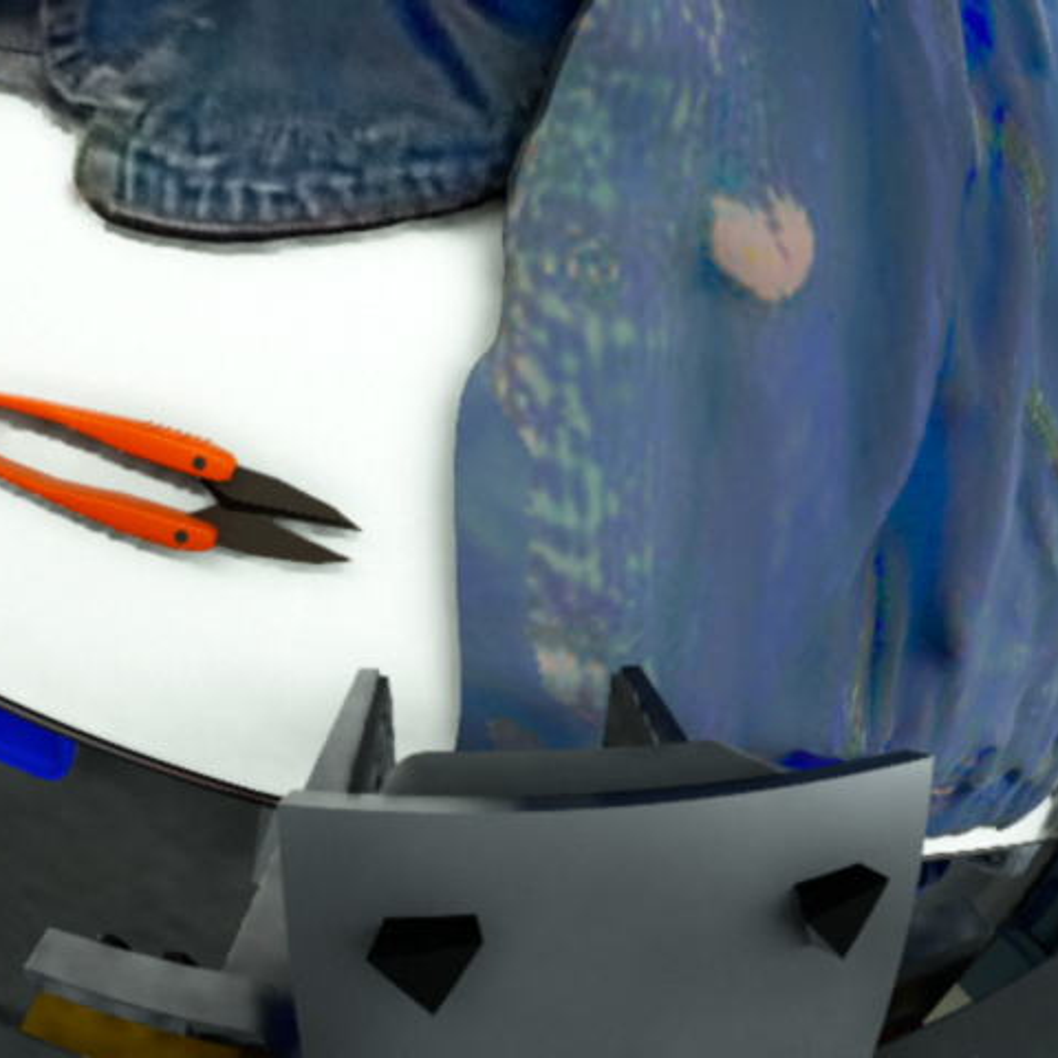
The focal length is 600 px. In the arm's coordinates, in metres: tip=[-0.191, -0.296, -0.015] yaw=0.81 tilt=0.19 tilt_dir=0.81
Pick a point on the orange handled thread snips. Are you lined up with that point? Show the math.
Orange handled thread snips: pixel (232, 525)
Where the gripper would land: (478, 673)
Gap right in the image ≈ -0.053 m
Gap up in the image ≈ 0.038 m
Image right, in the arm's axes = (cos(yaw), sin(yaw)) = (cos(0.81), sin(0.81)) = (0.689, 0.724)
Image up, in the arm's axes = (-sin(yaw), cos(yaw)) = (-0.724, 0.689)
Move = gap right × image right + gap up × image up = -0.053 × (0.689, 0.724) + 0.038 × (-0.724, 0.689) = (-0.064, -0.012) m
New position = tip + move = (-0.191, -0.296) + (-0.064, -0.012) = (-0.255, -0.308) m
Distance to move = √((-0.064)² + (-0.012)²) = 0.065 m
Lined up (within 0.02 m)? 0.065 ≥ 0.02, so no
